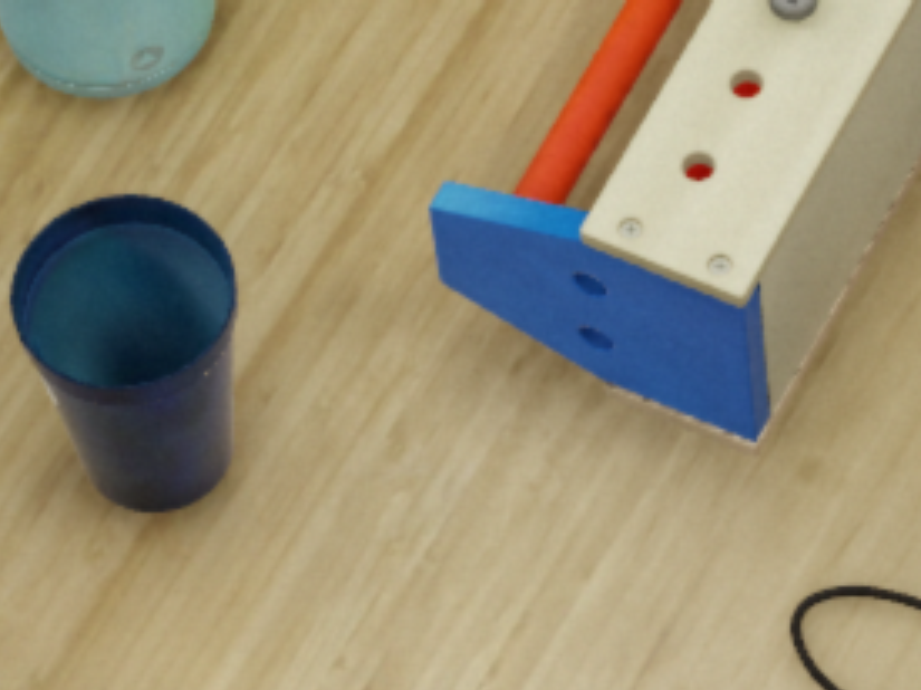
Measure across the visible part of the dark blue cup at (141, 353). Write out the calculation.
Actual size ≈ 8.0 cm
Edge pixels: (27, 353), (234, 353)
Size in the image = 234 - 27 = 207 px
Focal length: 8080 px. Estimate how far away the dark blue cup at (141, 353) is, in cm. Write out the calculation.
Depth = focal length × actual size / size in the image = 8080 × 8.0 / 207 = 312.3 cm
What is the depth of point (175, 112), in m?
3.213
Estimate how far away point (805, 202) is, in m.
3.051
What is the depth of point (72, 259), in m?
3.073
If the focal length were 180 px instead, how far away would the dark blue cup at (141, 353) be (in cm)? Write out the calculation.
Depth = focal length × actual size / size in the image = 180 × 8.0 / 207 = 7.0 cm
